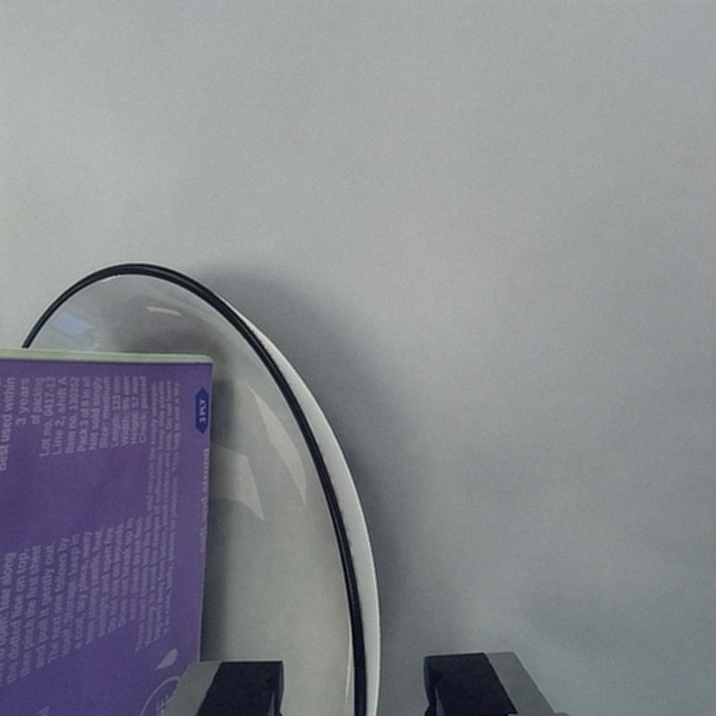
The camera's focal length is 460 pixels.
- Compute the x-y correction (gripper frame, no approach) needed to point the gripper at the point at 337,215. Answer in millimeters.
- left: 4 mm / up: 103 mm
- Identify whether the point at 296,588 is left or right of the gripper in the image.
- left
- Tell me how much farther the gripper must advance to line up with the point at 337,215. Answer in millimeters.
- 50 mm
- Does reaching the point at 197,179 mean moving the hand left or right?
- left
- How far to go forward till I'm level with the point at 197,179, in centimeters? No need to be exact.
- 9 cm
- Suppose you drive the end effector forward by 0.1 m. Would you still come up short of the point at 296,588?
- no
